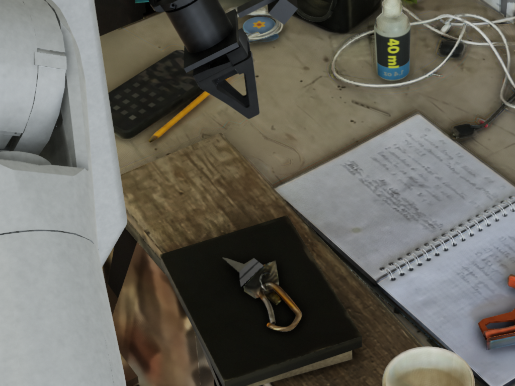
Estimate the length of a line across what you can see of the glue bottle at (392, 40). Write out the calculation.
Physical span: about 4.4 cm
Edge pixels: (374, 40), (410, 40)
Span in pixels = 410 - 374 = 36 px
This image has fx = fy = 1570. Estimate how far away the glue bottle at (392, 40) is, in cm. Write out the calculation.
Distance from the camera = focal length * physical span / span in pixels = 1570 * 4.4 / 36 = 191.9 cm
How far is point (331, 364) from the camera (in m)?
1.618
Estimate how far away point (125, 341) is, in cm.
233.2
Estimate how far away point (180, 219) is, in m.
1.801
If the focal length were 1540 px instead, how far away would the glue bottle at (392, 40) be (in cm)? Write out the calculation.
Distance from the camera = focal length * physical span / span in pixels = 1540 * 4.4 / 36 = 188.2 cm
